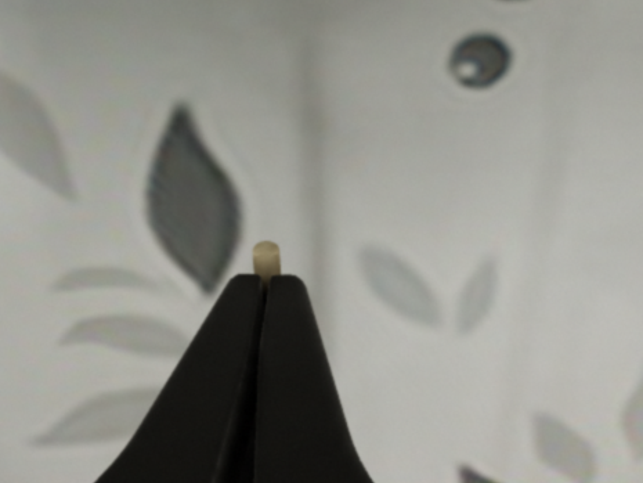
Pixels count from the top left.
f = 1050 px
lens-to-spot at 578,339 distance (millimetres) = 176
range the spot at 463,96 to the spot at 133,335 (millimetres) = 72
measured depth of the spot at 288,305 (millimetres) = 105
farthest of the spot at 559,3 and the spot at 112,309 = spot at 112,309
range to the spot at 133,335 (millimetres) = 178
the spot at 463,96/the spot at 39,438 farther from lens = spot at 39,438
